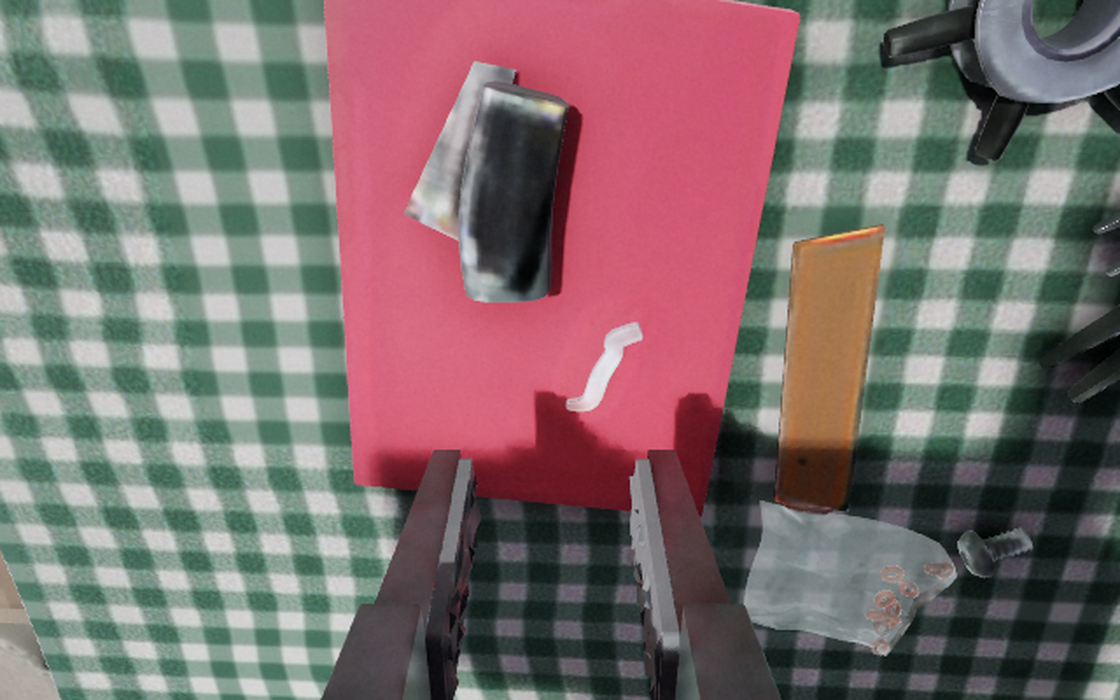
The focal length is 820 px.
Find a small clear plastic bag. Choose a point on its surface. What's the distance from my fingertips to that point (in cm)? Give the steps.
Where the fingertips would meet: pixel (554, 493), depth ≈ 13.5 cm
Small clear plastic bag: pixel (844, 564), depth ≈ 21.4 cm
Ahead = object depth - fingertip depth = 21.4 - 13.5 = 7.9 cm
Right of the fingertips ≈ 7.5 cm
Down from the fingertips ≈ 3.2 cm
Distance = sqrt(ahead^2 + right^2 + down^2) = sqrt(7.9^2 + 7.5^2 + 3.2^2) = 11.4 cm
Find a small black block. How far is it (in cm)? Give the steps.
Location: (499, 139)
Edge pixels: (472, 298), (495, 65)
Apparent size = sqrt((495 - 472)^2 + (298 - 65)^2) = 234 px
Actual size ≈ 4.6 cm
Depth = focal length * actual size / apparent size = 820 * 4.6 / 234 = 16.1 cm
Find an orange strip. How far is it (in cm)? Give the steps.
Location: (816, 473)
Edge pixels: (784, 360), (866, 371)
Apparent size = sqrt((866 - 784)^2 + (371 - 360)^2) = 83 px
Actual size ≈ 1.9 cm
Depth = focal length * actual size / apparent size = 820 * 1.9 / 83 = 18.8 cm
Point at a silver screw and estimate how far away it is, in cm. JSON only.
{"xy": [987, 553], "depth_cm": 20.5}
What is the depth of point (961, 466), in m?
0.205
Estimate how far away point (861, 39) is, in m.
0.162
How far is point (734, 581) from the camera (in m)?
0.226
